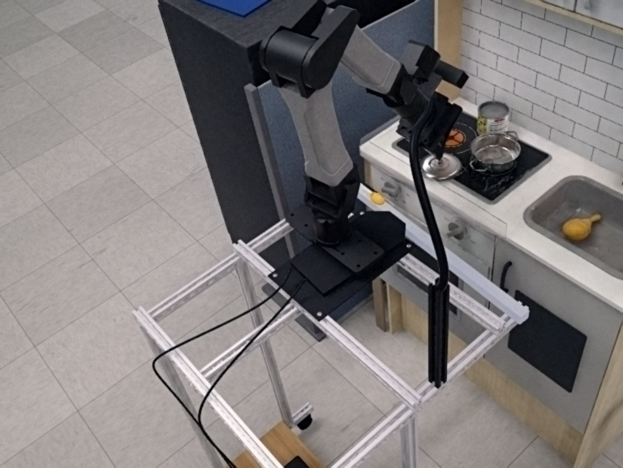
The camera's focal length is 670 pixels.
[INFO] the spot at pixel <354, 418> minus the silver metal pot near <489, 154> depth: 0.38 m
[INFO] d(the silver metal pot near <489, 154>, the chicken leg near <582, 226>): 0.24 m
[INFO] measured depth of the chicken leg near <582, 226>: 1.28 m
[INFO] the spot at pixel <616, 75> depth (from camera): 1.21 m
